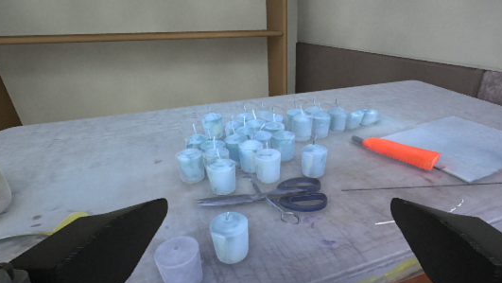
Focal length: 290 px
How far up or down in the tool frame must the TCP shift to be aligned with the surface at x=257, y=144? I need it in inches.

down 1.3 inches

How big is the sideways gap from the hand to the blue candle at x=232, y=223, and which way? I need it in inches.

left 1.8 inches

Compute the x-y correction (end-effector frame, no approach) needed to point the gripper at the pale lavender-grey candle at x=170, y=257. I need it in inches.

left 3.7 inches and down 3.6 inches

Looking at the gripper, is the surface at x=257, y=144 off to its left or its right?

left

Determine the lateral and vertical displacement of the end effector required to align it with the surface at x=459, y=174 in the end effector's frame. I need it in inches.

right 10.6 inches and down 2.9 inches

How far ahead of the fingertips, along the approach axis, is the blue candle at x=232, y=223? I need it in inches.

5.1 inches

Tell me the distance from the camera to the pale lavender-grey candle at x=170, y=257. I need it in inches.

9.7 inches

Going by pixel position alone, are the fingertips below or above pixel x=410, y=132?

below

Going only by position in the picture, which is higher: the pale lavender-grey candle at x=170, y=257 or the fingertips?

the fingertips

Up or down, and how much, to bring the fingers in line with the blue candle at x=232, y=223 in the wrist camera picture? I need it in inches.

down 3.1 inches

